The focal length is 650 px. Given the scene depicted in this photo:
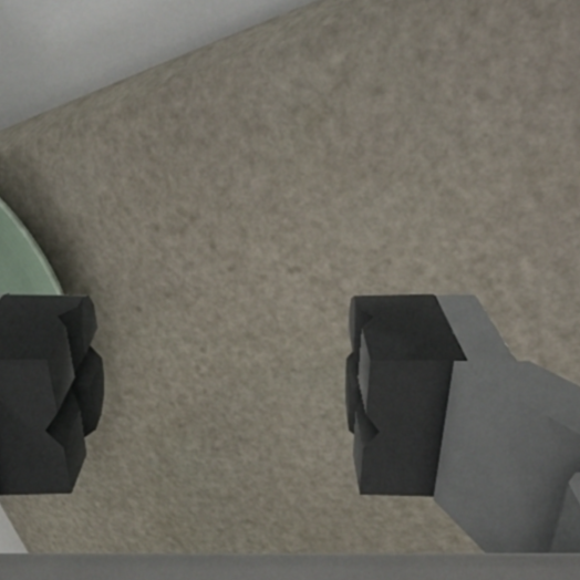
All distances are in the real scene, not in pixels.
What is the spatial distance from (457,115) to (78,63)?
0.625 ft

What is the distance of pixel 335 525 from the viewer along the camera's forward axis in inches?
11.90

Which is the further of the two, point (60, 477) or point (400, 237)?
point (400, 237)

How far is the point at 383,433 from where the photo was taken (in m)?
0.068

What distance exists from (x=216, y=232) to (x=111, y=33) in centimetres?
11.4

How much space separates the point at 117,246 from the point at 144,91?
2.62 inches

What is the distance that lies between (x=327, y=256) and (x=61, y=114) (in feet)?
0.433

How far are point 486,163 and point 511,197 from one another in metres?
0.014

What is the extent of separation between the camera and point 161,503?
0.341m

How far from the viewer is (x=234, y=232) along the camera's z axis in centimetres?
25.5

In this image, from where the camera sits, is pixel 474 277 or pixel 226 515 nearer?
pixel 474 277

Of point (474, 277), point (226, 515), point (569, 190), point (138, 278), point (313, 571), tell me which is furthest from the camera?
point (226, 515)

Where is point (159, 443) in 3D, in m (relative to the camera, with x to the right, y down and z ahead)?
(-0.064, 0.076, 0.321)

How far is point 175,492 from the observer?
0.333 m

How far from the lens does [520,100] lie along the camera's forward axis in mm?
200

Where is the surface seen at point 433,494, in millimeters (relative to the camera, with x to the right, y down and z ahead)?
(16, 22, 72)

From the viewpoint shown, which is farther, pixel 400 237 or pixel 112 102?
pixel 112 102

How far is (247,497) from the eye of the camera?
0.315 metres

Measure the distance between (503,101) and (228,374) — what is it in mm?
157

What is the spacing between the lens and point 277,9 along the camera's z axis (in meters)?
0.265

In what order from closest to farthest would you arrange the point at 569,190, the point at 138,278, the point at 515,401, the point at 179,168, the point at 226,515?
the point at 515,401
the point at 569,190
the point at 179,168
the point at 138,278
the point at 226,515

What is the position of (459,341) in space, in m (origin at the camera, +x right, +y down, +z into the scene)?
(0.017, 0.005, 0.068)

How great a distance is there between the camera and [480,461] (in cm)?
6.4
